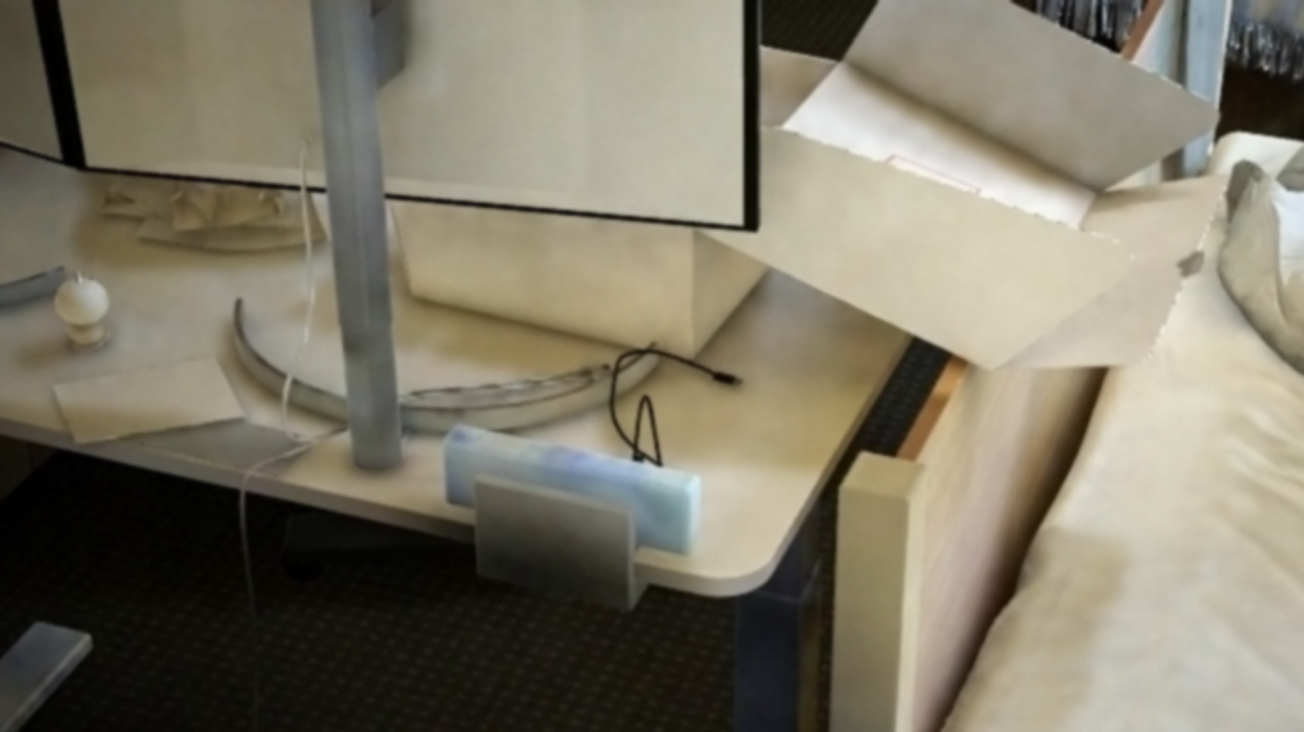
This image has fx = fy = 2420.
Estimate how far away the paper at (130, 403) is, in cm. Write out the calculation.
True size ≈ 14.7 cm
Edges: (64, 414), (230, 387)
Size in the image = √((230 − 64)² + (414 − 387)²) = 168 px
Depth = focal length × true size / size in the image = 2420 × 14.7 / 168 = 211.8 cm
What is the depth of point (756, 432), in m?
2.145
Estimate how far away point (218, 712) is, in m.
3.255
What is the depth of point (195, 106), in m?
2.049
